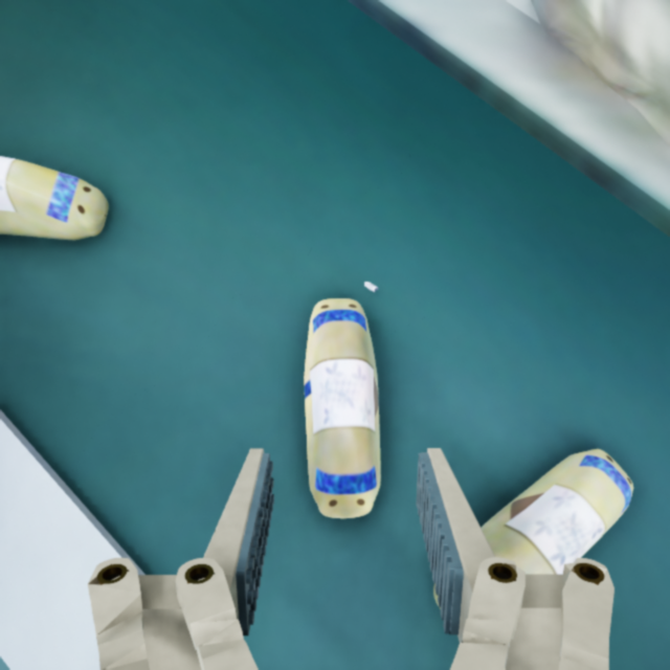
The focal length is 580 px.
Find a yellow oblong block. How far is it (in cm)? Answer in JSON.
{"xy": [350, 392], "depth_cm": 21.7}
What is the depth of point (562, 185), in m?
0.293
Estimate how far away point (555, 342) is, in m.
0.264
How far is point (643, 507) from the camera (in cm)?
24.1
